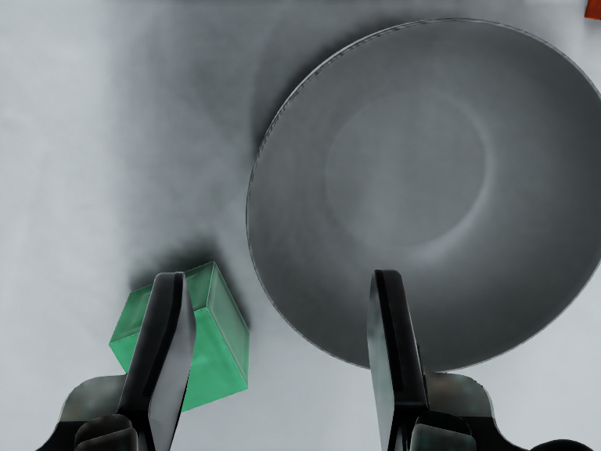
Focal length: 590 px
true distance the surface at (599, 120) to the surface at (489, 142) - 7 centimeters.
sensor-to-surface at (489, 142) distance - 32 centimeters.
d(the surface at (295, 301), the surface at (73, 20)) - 18 centimeters.
depth of the surface at (237, 137) - 32 centimeters.
true distance the surface at (67, 180) to the surface at (203, 256) - 8 centimeters.
